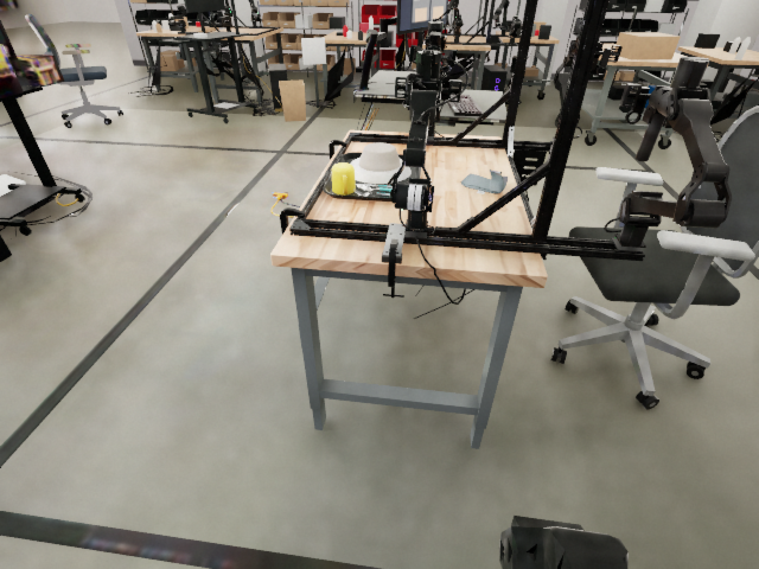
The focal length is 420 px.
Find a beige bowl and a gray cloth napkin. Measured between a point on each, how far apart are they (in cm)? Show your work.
Beige bowl: pixel (389, 157), depth ≈ 161.0 cm
Gray cloth napkin: pixel (490, 184), depth ≈ 153.0 cm
Offset in the image plane ≈ 38.4 cm
Depth offset = 161.0 - 153.0 = 8.0 cm
Total distance = √(offset in the image plane² + depth offset²) = √(38.4² + 8.0²) = 39.2 cm
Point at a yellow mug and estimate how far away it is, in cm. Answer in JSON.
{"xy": [339, 173], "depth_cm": 147.2}
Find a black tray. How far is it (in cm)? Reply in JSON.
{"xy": [374, 197], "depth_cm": 145.1}
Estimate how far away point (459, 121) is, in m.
2.277
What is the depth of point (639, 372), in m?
1.806
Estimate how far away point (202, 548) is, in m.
1.342
